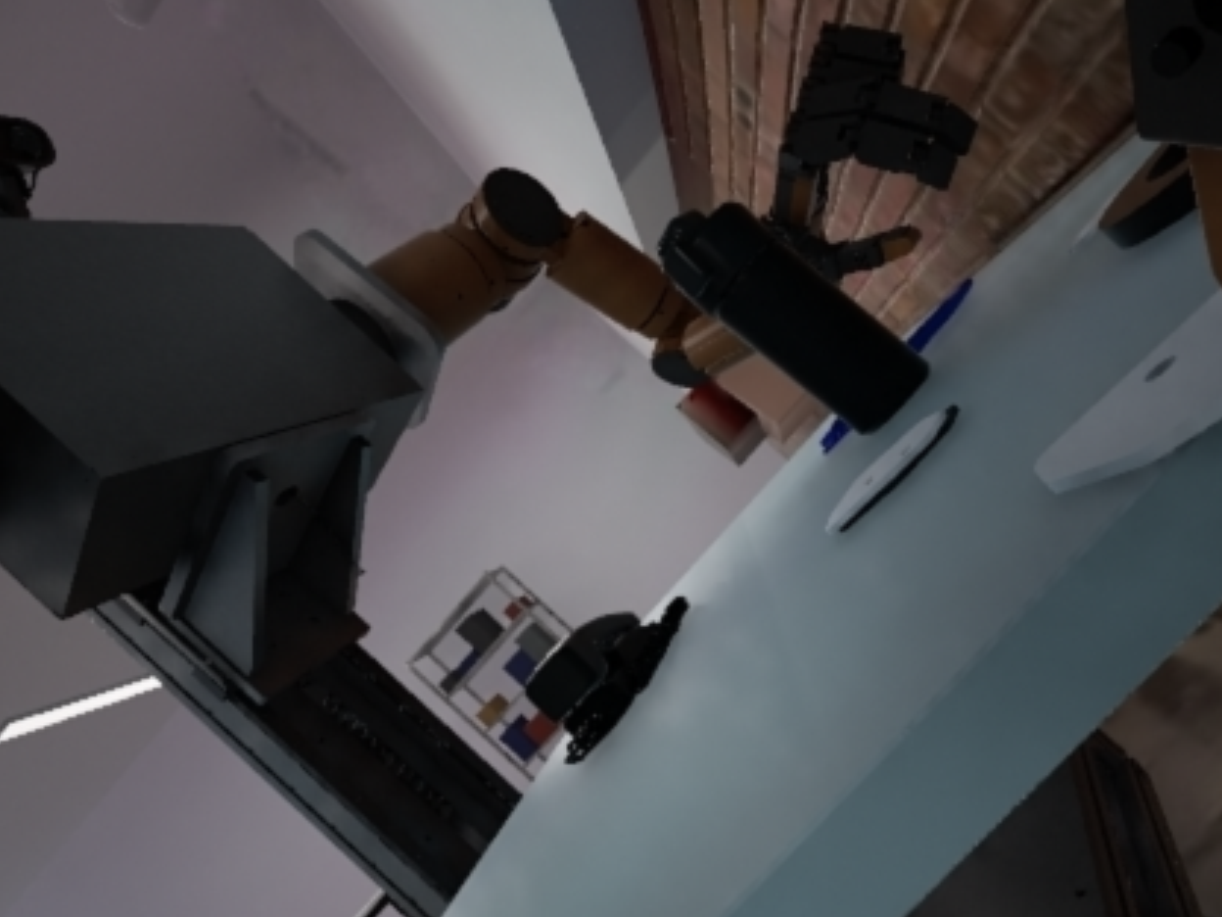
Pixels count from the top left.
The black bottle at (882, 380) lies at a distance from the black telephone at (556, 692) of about 30.9 cm.
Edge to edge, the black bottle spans 6.8 cm.
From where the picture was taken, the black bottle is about 49.5 cm away.
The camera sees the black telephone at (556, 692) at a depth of 48.0 cm.
